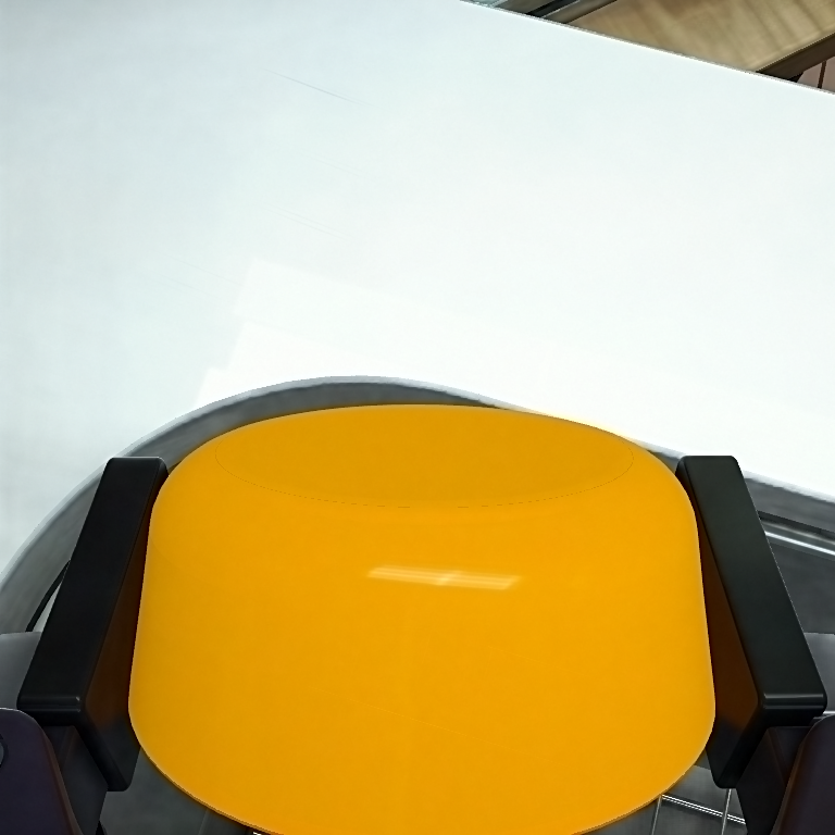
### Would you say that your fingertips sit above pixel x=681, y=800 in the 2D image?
yes

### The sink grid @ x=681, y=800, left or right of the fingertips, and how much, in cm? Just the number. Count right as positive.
+10.6

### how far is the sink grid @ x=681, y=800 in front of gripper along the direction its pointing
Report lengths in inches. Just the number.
2.3

